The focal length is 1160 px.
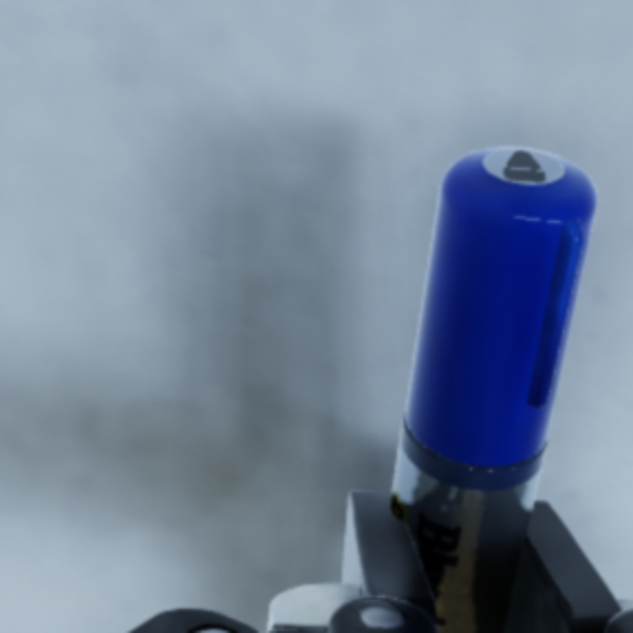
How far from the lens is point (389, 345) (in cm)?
17.3

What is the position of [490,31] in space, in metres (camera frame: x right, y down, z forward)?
(0.021, -0.035, 0.149)

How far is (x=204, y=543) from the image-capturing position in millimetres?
192

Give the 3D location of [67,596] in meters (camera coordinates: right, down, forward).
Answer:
(-0.044, 0.049, 0.198)

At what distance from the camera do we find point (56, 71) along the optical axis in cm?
14.9

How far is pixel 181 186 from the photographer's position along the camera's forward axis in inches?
6.22

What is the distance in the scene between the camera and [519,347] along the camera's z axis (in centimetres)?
13.2

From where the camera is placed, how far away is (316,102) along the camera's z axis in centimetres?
15.2

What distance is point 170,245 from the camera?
16.3 centimetres

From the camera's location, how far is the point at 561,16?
148 mm

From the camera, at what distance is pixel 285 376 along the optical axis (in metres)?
0.175

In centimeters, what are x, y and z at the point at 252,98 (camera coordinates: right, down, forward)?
(-0.8, -2.8, 15.2)
